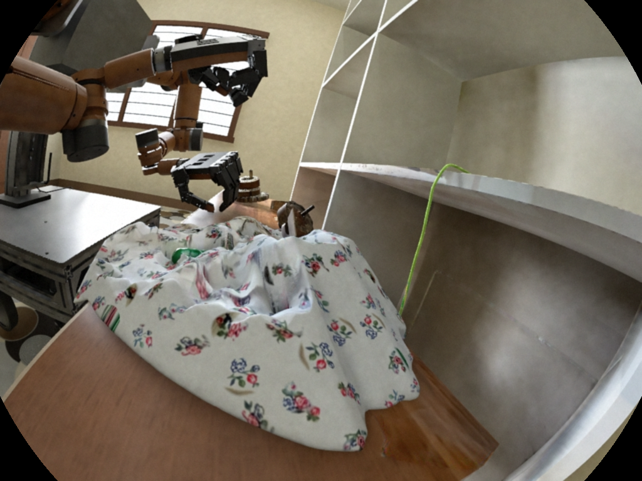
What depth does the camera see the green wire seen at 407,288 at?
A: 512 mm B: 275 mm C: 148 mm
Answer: B
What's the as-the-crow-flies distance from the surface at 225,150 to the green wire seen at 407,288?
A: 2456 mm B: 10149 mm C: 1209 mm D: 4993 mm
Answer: A
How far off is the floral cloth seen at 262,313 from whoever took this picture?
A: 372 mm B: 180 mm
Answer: B
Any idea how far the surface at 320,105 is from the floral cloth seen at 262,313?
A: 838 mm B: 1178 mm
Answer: B
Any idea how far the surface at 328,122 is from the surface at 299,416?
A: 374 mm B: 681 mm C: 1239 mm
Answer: C
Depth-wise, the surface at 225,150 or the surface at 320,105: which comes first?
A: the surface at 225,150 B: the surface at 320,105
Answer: B
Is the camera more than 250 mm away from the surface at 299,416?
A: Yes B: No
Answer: B
